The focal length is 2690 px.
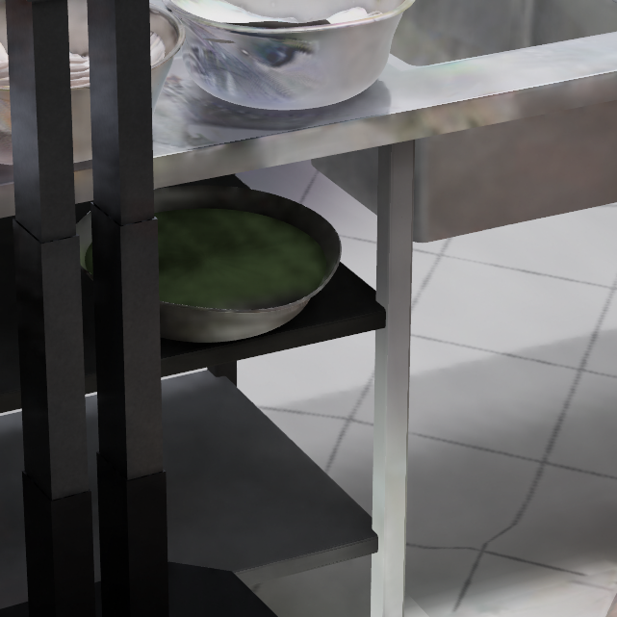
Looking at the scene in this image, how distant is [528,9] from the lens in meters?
4.06

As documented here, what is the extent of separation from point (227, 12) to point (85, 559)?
821 mm

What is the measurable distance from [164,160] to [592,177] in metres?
0.79

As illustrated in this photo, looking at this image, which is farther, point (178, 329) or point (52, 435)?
point (178, 329)

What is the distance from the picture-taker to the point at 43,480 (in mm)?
3031

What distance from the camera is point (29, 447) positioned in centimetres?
304.9

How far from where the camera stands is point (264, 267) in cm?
355.6

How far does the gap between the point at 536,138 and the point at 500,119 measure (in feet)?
0.87

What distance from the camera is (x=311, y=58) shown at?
3334 mm

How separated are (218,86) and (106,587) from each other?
0.65 metres

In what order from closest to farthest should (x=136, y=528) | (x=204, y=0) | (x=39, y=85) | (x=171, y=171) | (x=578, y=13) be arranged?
(x=39, y=85) → (x=136, y=528) → (x=171, y=171) → (x=204, y=0) → (x=578, y=13)

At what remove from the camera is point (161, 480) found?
308.3cm

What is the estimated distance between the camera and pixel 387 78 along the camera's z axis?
11.537 ft

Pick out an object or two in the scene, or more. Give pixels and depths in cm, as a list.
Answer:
- large metal bowl (331, 78): 336.3 cm

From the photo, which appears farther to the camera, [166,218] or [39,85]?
[166,218]

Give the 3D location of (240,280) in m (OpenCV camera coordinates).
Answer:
(-0.089, -0.037, 3.524)

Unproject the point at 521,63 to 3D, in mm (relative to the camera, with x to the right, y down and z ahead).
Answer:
(282, -325, 3570)

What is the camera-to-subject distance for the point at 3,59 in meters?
3.40
